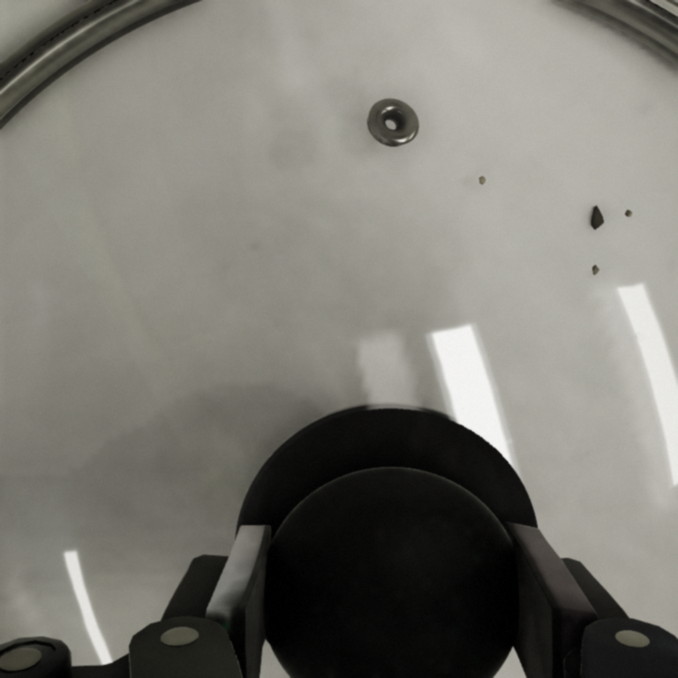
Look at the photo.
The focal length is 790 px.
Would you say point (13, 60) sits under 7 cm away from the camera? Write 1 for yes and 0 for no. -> 0
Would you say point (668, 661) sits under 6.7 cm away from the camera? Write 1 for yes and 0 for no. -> 0
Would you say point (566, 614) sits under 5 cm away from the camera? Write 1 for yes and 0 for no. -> 0
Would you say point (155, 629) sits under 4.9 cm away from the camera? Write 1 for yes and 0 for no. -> 0
